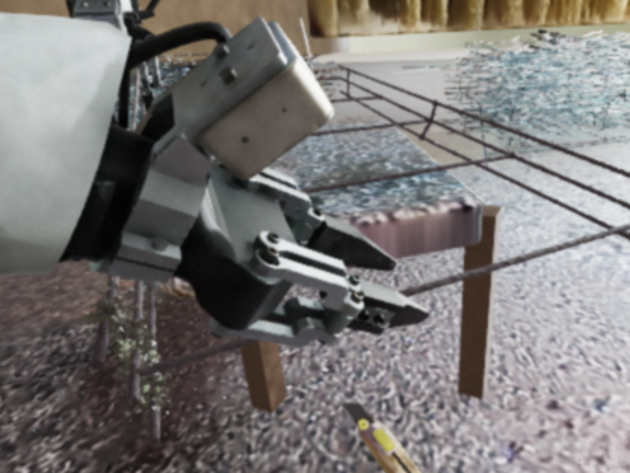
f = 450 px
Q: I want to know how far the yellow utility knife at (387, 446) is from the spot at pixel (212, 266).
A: Somewhere around 34.0 centimeters.
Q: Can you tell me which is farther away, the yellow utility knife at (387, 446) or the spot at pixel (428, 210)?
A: My answer is the yellow utility knife at (387, 446).
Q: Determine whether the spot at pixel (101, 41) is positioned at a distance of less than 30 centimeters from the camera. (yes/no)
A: Yes.
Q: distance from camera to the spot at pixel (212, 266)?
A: 16.5 centimeters or so.
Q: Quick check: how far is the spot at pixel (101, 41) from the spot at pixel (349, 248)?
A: The distance is about 14.8 centimeters.
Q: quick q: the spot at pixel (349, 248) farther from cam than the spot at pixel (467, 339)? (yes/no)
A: No.
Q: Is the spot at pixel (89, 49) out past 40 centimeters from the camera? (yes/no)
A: No.
